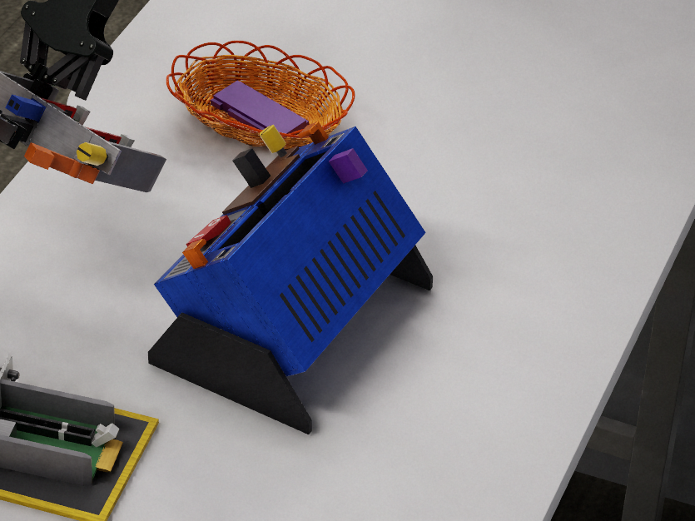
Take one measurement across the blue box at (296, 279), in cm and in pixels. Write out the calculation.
Real span ≈ 23.0 cm
Opposite edges: (205, 389), (386, 173)
Span in the image = √((386 − 205)² + (389 − 173)²) = 282 px
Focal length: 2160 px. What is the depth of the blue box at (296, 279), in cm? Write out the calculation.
Distance = focal length × real span / span in the image = 2160 × 23.0 / 282 = 176.2 cm
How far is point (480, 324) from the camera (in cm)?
179.2
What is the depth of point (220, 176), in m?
1.937
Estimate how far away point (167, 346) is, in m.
1.728
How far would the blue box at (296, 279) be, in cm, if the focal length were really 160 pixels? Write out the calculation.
Distance = focal length × real span / span in the image = 160 × 23.0 / 282 = 13.0 cm
